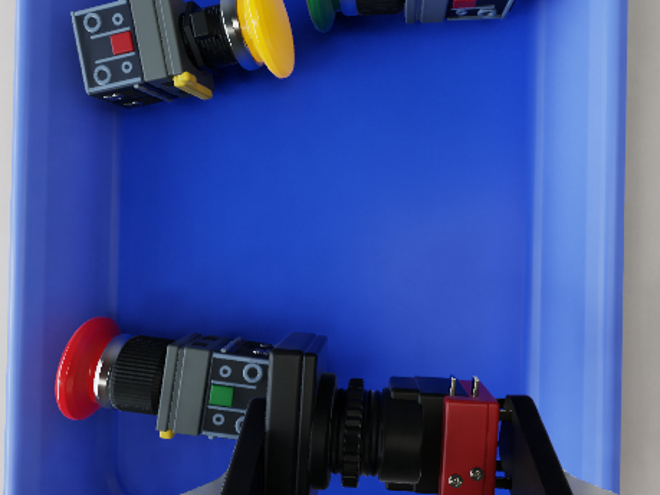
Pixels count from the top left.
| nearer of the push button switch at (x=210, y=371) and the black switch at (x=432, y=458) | the black switch |
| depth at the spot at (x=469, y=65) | 19.3 cm |
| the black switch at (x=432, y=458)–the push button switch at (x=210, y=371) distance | 9.2 cm |
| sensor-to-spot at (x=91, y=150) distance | 21.0 cm |
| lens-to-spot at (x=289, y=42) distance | 19.2 cm |
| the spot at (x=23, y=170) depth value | 19.0 cm |
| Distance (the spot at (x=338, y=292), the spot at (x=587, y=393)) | 10.0 cm |
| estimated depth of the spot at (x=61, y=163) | 20.0 cm |
